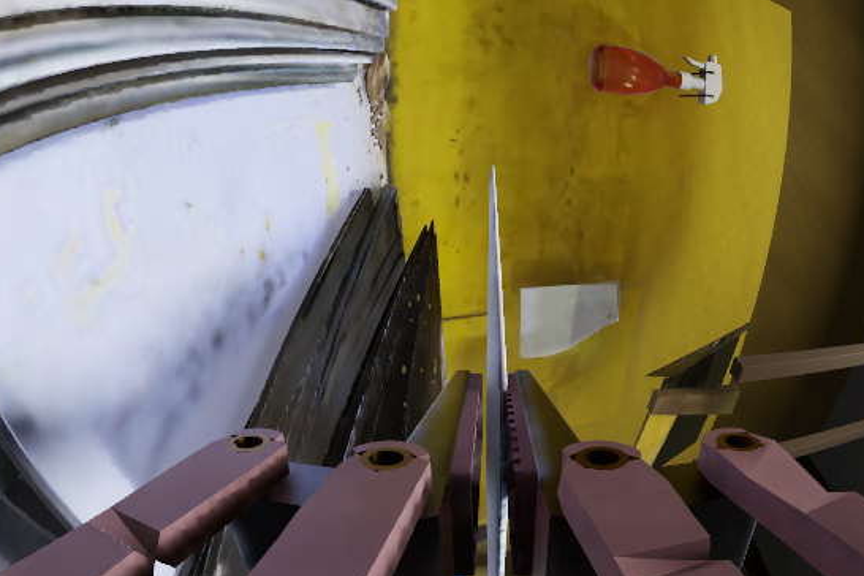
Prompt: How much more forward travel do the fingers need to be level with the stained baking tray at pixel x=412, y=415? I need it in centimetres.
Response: 22.4 centimetres

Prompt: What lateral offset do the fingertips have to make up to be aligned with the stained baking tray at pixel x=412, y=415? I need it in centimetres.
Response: 7.0 centimetres left

